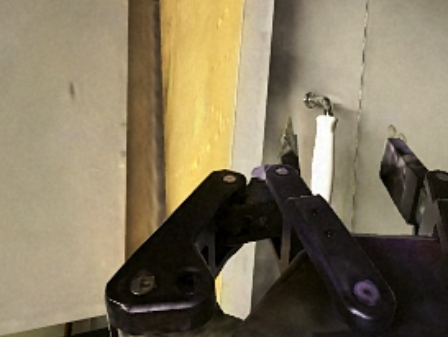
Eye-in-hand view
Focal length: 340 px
### What is the depth gap between the gripper fingertips and the spot at pixel [379, 226], along the approach direction only (m)?
About 0.159m.

### Should the end effector go left or right so it's aligned with the spot at pixel [363, 60]?
Right.

### how far forward along the gripper's pointing direction is the spot at pixel [363, 60] relative to the finger tips
Report lengths in m.
About 0.209m.

### I'm trying to aim at the spot at pixel [379, 226] — tell me the sideways and up/down shift. Report lengths in m.
0.088m to the right, 0.173m down.

